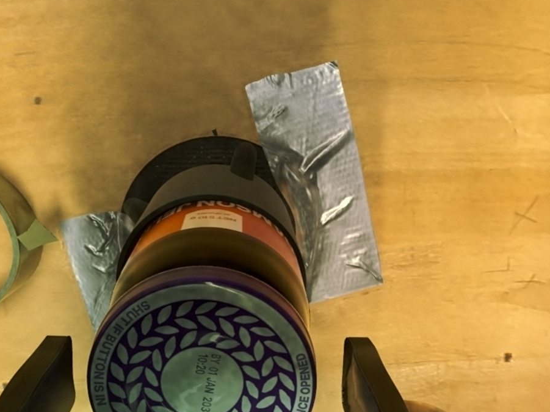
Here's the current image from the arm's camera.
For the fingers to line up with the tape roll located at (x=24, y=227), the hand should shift 3.9 in to the left.
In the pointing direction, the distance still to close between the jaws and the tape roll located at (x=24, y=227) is 3.8 in.
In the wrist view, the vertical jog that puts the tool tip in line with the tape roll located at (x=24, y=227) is 0.3 in up.
